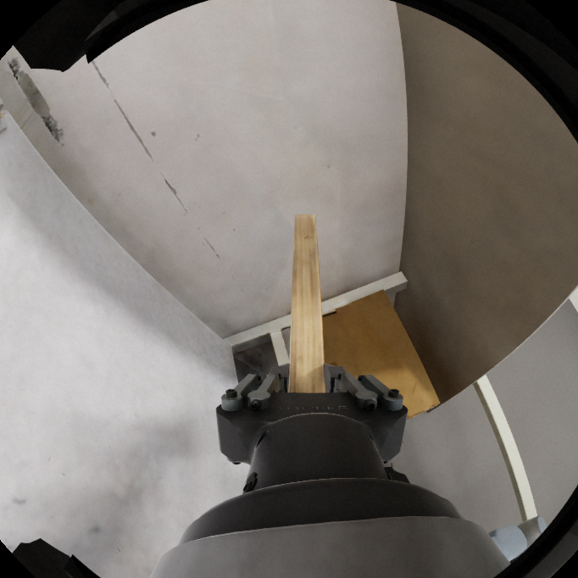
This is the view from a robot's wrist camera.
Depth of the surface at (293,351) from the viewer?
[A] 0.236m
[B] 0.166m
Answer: A
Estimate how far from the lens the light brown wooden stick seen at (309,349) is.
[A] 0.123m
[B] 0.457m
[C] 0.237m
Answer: C
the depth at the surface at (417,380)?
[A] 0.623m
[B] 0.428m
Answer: A
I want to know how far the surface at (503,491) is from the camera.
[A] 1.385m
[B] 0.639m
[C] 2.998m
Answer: B
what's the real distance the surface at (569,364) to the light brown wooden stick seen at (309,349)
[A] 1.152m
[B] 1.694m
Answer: B
